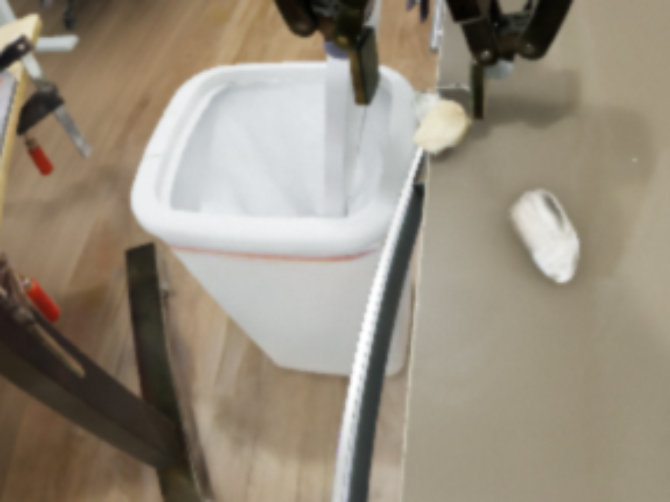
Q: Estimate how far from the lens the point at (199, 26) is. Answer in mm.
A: 1960
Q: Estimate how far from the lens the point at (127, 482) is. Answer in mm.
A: 1151
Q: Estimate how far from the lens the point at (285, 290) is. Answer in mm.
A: 845
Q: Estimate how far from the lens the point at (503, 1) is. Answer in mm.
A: 344
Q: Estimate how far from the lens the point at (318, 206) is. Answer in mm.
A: 1076
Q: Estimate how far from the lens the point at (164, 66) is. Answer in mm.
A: 1866
